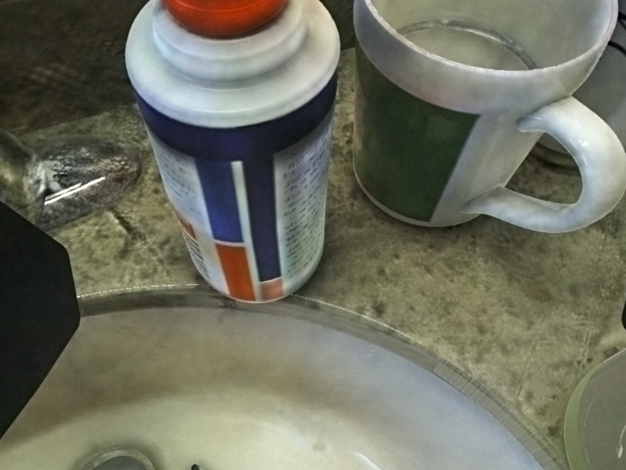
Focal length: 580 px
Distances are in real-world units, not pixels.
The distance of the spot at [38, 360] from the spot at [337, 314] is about 19.9 cm.
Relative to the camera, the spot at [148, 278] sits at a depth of 26.5 cm.
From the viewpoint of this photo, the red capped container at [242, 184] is 17.9 cm away.
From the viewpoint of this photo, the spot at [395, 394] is 30.4 cm away.
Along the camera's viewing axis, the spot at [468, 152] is 22.1 cm out.
